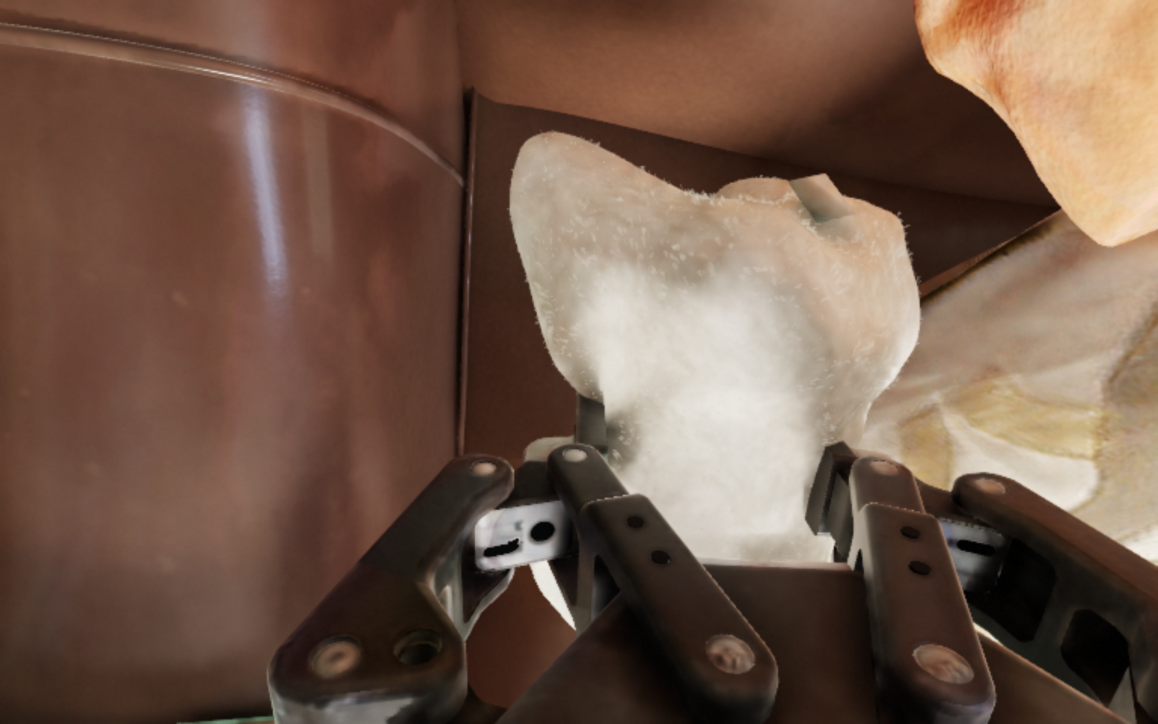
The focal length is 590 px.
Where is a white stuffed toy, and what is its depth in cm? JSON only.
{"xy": [697, 346], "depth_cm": 12.9}
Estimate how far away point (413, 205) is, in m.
0.22
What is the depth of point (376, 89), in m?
0.19
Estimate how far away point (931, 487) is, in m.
0.13
